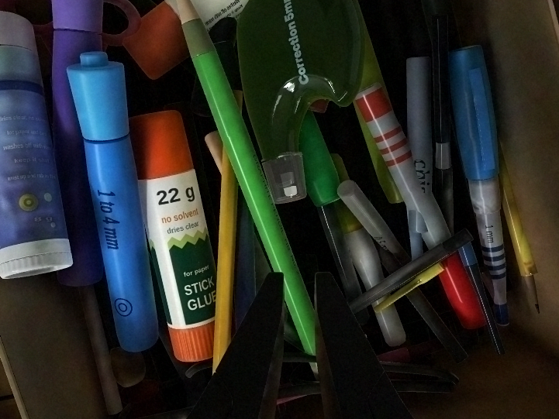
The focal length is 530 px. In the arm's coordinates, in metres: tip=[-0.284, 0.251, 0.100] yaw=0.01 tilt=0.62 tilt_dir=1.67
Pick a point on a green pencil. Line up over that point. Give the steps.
Green pencil: pixel (259, 190)
Where the gripper would land: (312, 226)
Gap right in the picture ≈ -0.018 m
Gap up in the picture ≈ 0.021 m
Picture right, in the arm's axes = (cos(yaw), sin(yaw)) = (cos(0.01), sin(0.01)) = (1.000, 0.010)
Picture up, in the arm's axes = (-sin(yaw), cos(yaw)) = (-0.010, 1.000)
Move = gap right * picture right + gap up * picture up = -0.018 * (1.000, 0.010) + 0.021 * (-0.010, 1.000) = (-0.018, 0.021) m
Target = tip + move = (-0.284, 0.251) + (-0.018, 0.021) = (-0.302, 0.272) m
Distance to move = sqrt((-0.018)^2 + 0.021^2) = 0.028 m
Lined up before moving (within 0.02 m)? 0.028 >= 0.02, so no
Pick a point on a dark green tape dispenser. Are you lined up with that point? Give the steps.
Dark green tape dispenser: pixel (298, 68)
Where the gripper would land: (312, 226)
Gap right in the picture ≈ -0.003 m
Gap up in the picture ≈ 0.064 m
Picture right, in the arm's axes = (cos(yaw), sin(yaw)) = (cos(0.01), sin(0.01)) = (1.000, 0.010)
Picture up, in the arm's axes = (-sin(yaw), cos(yaw)) = (-0.010, 1.000)
Move = gap right * picture right + gap up * picture up = -0.003 * (1.000, 0.010) + 0.064 * (-0.010, 1.000) = (-0.004, 0.064) m
Target = tip + move = (-0.284, 0.251) + (-0.004, 0.064) = (-0.288, 0.315) m
Distance to move = sqrt((-0.004)^2 + 0.064^2) = 0.064 m
Lined up (within 0.02 m)? 0.064 >= 0.02, so no
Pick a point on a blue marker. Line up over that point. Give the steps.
Blue marker: pixel (119, 177)
Where the gripper would land: (312, 226)
Gap right in the picture ≈ -0.065 m
Gap up in the picture ≈ 0.026 m
Picture right, in the arm's axes = (cos(yaw), sin(yaw)) = (cos(0.01), sin(0.01)) = (1.000, 0.010)
Picture up, in the arm's axes = (-sin(yaw), cos(yaw)) = (-0.010, 1.000)
Move = gap right * picture right + gap up * picture up = -0.065 * (1.000, 0.010) + 0.026 * (-0.010, 1.000) = (-0.065, 0.025) m
Target = tip + move = (-0.284, 0.251) + (-0.065, 0.025) = (-0.349, 0.276) m
Distance to move = sqrt((-0.065)^2 + 0.025^2) = 0.070 m
Lined up before moving (within 0.02 m)? 0.070 >= 0.02, so no
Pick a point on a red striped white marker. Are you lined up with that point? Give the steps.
Red striped white marker: pixel (395, 144)
Where the gripper would land: (312, 226)
Gap right in the picture ≈ 0.034 m
Gap up in the picture ≈ 0.038 m
Picture right, in the arm's axes = (cos(yaw), sin(yaw)) = (cos(0.01), sin(0.01)) = (1.000, 0.010)
Picture up, in the arm's axes = (-sin(yaw), cos(yaw)) = (-0.010, 1.000)
Move = gap right * picture right + gap up * picture up = 0.034 * (1.000, 0.010) + 0.038 * (-0.010, 1.000) = (0.034, 0.038) m
Target = tip + move = (-0.284, 0.251) + (0.034, 0.038) = (-0.250, 0.289) m
Distance to move = sqrt(0.034^2 + 0.038^2) = 0.051 m
Lined up (within 0.02 m)? 0.051 >= 0.02, so no
